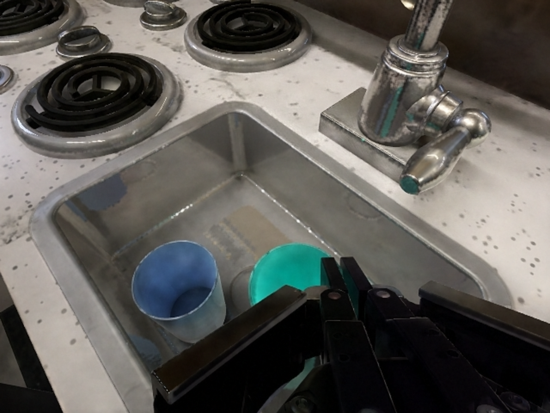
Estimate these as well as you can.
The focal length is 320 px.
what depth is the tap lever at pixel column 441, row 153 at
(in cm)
16.4 cm
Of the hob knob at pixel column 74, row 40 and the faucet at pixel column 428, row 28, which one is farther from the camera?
The hob knob
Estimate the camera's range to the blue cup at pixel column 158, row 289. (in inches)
8.3 in
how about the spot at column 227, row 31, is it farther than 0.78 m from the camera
No
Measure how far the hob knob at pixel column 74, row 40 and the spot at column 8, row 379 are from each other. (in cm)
70.6 cm
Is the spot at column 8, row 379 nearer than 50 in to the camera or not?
Yes
